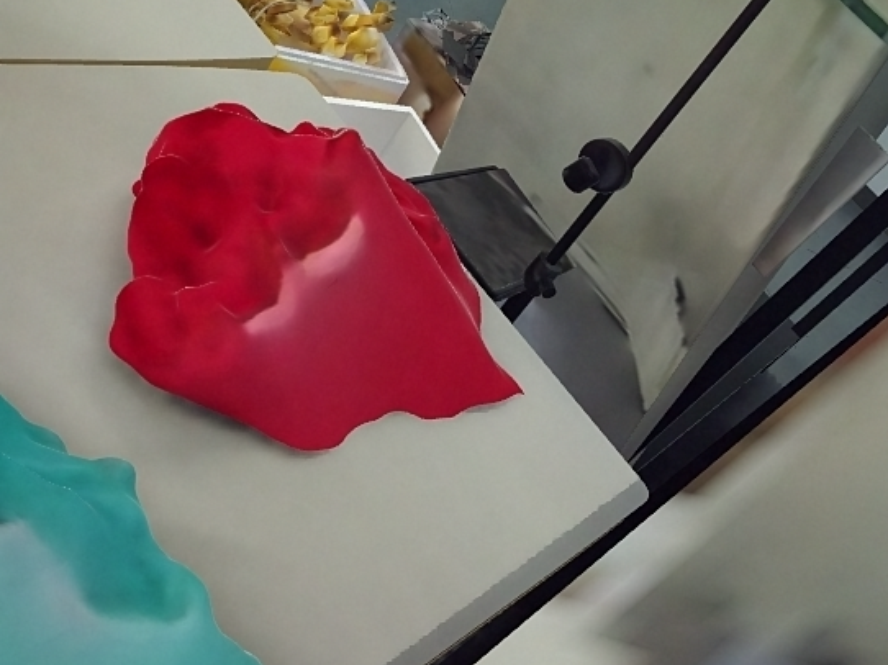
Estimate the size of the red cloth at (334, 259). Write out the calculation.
True size ≈ 18.5 cm
Endpoints: (294, 447), (361, 137)
Size in the image = √((361 − 294)² + (447 − 137)²) = 317 px
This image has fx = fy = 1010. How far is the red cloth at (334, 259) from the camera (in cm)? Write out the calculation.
Distance = focal length × true size / size in the image = 1010 × 18.5 / 317 = 58.9 cm
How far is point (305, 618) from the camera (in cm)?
47.6
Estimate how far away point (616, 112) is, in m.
1.211
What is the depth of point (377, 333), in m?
0.592
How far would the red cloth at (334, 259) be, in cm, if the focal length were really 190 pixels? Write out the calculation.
Distance = focal length × true size / size in the image = 190 × 18.5 / 317 = 11.1 cm
